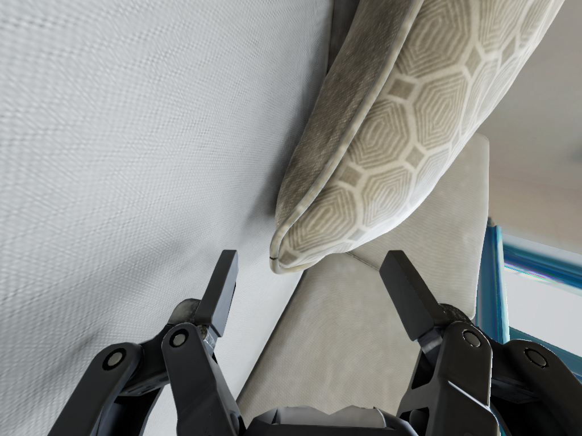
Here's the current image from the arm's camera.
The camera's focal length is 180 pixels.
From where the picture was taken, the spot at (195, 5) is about 61mm away.
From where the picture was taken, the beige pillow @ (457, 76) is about 110mm away.
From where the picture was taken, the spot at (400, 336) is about 409mm away.
